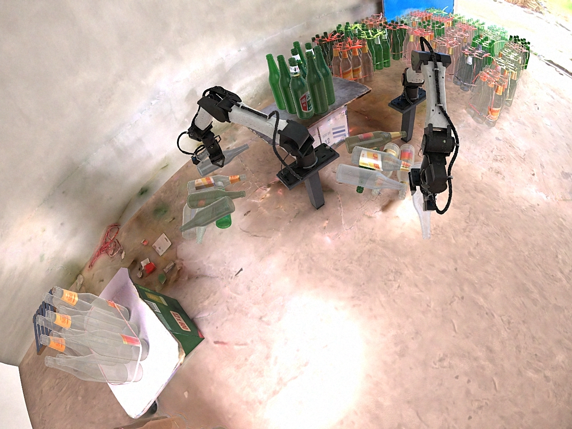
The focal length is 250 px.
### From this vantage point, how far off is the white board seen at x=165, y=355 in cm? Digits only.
56.2

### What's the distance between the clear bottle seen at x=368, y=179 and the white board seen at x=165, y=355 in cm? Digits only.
88.6

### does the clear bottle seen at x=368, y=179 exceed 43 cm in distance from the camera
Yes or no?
Yes.

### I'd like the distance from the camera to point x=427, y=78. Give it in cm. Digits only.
50.7

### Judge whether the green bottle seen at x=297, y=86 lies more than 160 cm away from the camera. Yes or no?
No.

